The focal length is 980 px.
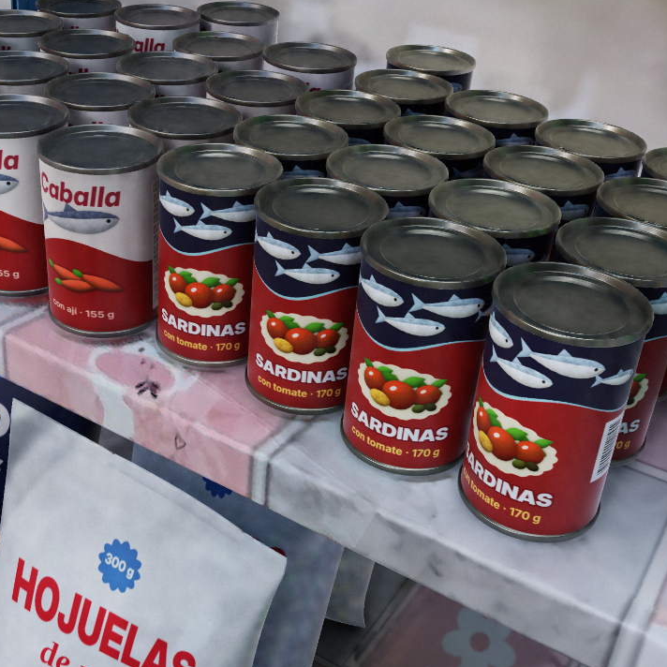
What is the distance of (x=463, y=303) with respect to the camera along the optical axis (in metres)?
0.354

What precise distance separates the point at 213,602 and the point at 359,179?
27.5 centimetres

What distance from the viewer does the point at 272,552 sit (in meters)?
0.551

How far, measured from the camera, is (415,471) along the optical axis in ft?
1.278

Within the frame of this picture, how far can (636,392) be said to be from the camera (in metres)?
0.389

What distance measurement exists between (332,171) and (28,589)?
0.363 m

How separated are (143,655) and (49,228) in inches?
11.25

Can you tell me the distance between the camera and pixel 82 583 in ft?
1.996

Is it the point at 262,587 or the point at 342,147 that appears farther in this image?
the point at 262,587

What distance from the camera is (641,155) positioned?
18.81 inches

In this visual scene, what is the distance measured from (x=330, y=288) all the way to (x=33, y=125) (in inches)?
6.97

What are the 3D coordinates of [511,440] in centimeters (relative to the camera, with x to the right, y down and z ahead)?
(6.3, 3.8, 34.9)

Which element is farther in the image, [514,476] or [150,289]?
[150,289]

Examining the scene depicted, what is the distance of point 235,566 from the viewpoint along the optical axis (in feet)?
1.854

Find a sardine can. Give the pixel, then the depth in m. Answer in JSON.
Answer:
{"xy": [548, 462], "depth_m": 0.347}

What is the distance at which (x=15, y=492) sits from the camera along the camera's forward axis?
0.636m

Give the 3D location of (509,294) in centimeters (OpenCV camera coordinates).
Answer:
(6.2, -1.4, 34.8)

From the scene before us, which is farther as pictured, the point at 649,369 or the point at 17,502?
the point at 17,502
